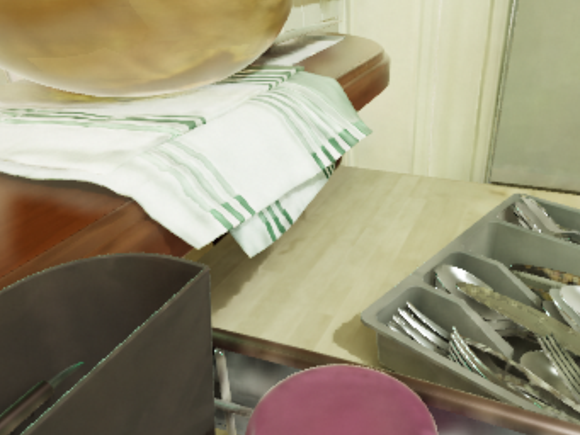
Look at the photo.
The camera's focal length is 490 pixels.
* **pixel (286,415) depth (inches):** 5.6
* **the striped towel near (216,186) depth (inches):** 10.9
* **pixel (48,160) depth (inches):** 10.7
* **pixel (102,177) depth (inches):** 9.9
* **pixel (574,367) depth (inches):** 11.6
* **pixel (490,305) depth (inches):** 13.5
